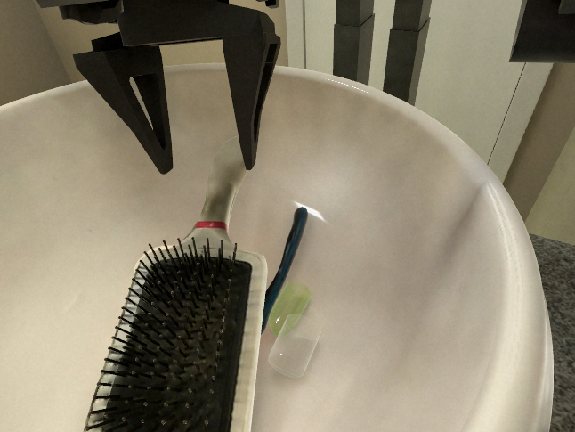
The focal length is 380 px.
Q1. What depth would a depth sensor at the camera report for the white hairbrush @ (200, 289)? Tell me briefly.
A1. 0.215m.

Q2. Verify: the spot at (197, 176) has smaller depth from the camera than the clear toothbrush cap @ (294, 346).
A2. no

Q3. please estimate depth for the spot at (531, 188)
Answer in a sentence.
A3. The spot at (531, 188) sits about 1.354m away.

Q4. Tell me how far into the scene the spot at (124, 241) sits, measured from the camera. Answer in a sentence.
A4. I'd estimate 0.309m.

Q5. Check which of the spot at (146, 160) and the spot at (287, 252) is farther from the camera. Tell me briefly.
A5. Probably the spot at (146, 160).

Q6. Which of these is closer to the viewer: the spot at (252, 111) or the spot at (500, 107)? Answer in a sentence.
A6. The spot at (252, 111) sits closer.

